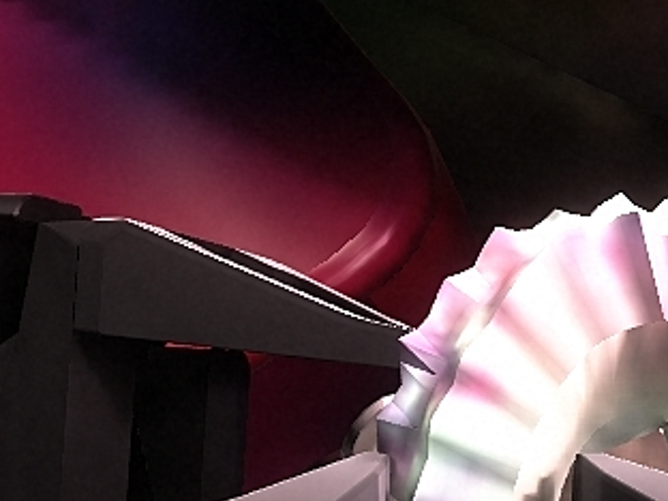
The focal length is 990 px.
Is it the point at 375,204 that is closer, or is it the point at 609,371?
the point at 609,371

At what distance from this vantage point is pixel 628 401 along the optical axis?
89mm

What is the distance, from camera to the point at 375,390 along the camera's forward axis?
48.2cm

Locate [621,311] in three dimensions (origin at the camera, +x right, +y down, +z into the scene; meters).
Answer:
(0.024, 0.005, 0.079)

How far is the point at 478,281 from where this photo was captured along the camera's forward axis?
8.5 cm

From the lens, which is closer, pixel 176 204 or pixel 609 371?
pixel 609 371

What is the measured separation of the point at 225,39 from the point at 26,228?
0.335 m

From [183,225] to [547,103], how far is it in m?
0.668

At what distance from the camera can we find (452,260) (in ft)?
1.563

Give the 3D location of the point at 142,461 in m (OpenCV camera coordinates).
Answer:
(-0.044, 0.049, 0.232)

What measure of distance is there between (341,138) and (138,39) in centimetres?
12.5

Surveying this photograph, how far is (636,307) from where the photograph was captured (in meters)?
0.079

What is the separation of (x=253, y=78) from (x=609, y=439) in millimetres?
415

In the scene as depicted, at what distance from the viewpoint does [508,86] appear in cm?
106.4

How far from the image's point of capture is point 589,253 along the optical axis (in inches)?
3.09

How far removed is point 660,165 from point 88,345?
88.5 cm

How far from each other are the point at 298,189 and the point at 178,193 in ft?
0.183

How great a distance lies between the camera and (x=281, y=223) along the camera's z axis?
0.448 metres

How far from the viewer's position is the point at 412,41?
44.24 inches

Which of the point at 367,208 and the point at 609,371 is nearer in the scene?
the point at 609,371

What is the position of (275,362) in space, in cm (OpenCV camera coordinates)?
(-2.5, 4.9, 43.3)
